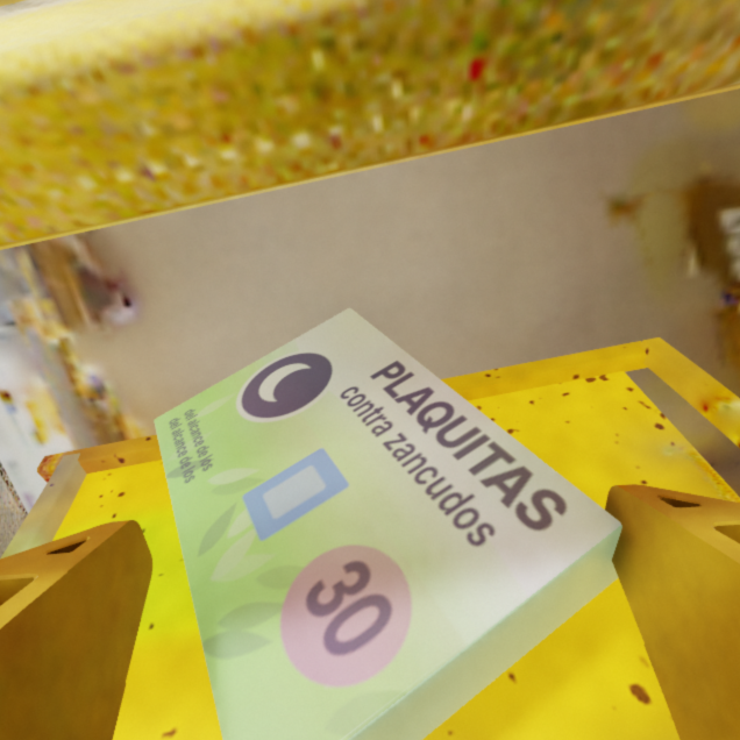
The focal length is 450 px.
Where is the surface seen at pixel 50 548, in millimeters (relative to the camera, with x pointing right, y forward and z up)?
(-55, 79, -31)

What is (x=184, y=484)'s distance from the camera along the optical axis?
0.437 ft

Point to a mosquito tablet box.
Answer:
[428,534]

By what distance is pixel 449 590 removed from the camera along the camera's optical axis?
0.087 m

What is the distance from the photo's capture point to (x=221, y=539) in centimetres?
11.2

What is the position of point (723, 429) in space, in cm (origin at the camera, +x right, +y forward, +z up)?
(13.9, 17.7, -2.4)

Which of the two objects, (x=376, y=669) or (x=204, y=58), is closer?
(x=204, y=58)

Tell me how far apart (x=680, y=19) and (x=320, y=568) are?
0.100 metres

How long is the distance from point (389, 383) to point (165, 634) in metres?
0.116

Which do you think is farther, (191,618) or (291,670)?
(191,618)

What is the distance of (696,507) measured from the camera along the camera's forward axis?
0.077 metres

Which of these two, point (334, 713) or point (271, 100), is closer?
point (271, 100)

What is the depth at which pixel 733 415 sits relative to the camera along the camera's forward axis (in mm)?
172

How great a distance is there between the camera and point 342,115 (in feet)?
0.097

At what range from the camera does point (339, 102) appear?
2.9 centimetres

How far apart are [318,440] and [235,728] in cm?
6.8

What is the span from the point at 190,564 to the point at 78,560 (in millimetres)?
39

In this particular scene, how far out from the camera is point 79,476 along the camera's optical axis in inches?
8.67
